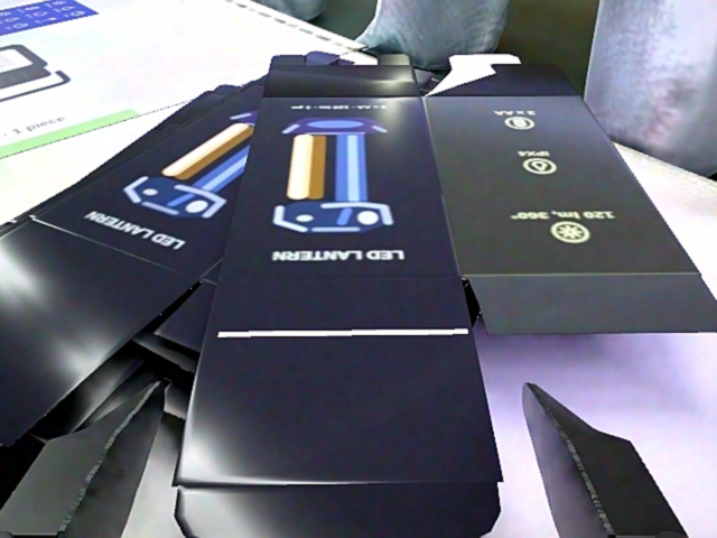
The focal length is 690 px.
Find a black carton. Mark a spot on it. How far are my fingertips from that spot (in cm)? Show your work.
Where the fingertips would meet: at (343, 378), depth ≈ 17.7 cm
Black carton: at (374, 450), depth ≈ 16.4 cm
Ahead = object depth - fingertip depth = 16.4 - 17.7 = -1.3 cm
Right of the fingertips ≈ 0.8 cm
Down from the fingertips ≈ 1.5 cm
Distance = sqrt(ahead^2 + right^2 + down^2) = sqrt((-1.3)^2 + 0.8^2 + 1.5^2) = 2.1 cm
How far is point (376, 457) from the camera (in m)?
0.162
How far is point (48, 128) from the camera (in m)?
0.379
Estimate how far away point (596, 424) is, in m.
0.213
